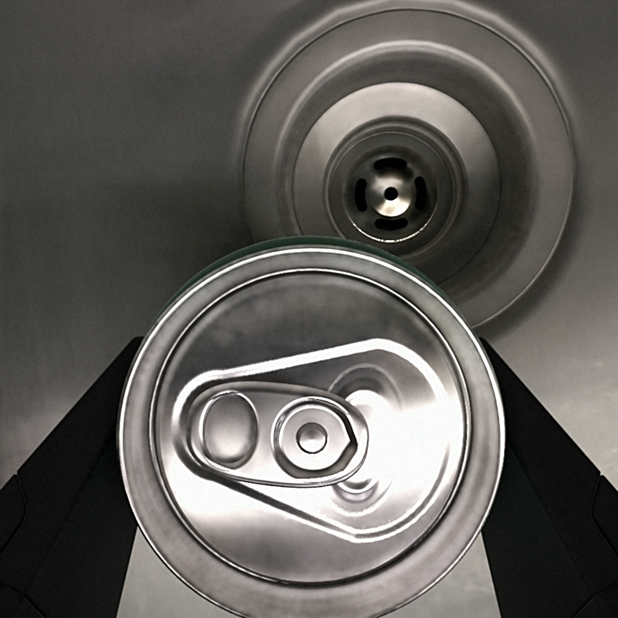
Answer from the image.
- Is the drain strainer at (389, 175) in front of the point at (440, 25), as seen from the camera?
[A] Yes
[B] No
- B
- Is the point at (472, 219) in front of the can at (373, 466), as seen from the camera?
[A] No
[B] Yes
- A
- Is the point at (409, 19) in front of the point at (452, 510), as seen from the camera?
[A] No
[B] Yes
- A
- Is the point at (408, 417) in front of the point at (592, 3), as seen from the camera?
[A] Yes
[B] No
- A
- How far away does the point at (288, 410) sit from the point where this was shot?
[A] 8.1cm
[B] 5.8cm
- A
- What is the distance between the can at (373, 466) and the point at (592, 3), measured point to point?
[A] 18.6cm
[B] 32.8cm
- A
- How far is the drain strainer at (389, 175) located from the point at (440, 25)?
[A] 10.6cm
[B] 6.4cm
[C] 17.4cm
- B
